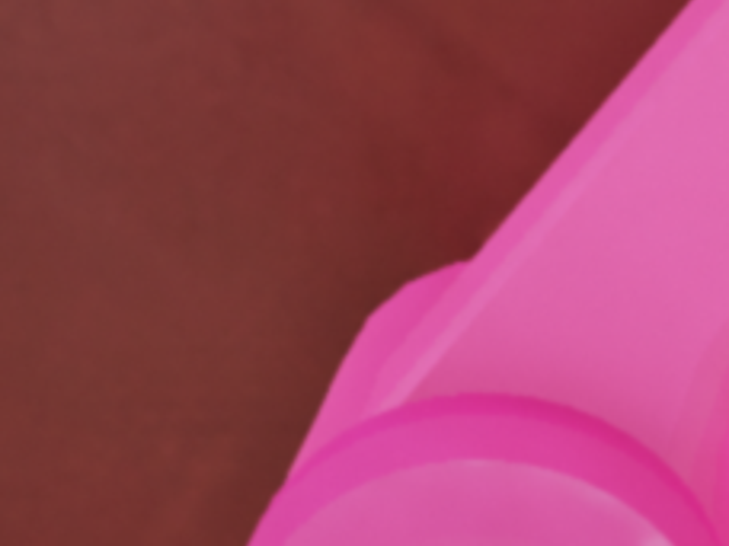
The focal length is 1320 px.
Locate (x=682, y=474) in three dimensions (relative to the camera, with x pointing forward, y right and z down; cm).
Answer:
(7.6, 1.9, 1.2)

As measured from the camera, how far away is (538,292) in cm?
7.3

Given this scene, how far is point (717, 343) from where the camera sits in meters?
0.073

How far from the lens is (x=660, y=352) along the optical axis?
2.88 inches

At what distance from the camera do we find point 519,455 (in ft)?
0.231

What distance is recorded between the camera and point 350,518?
0.235 feet

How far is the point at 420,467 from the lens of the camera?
71 mm

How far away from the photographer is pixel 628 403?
0.074 m

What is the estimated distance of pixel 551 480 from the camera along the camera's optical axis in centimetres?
7.0

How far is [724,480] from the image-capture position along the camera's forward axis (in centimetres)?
8.0
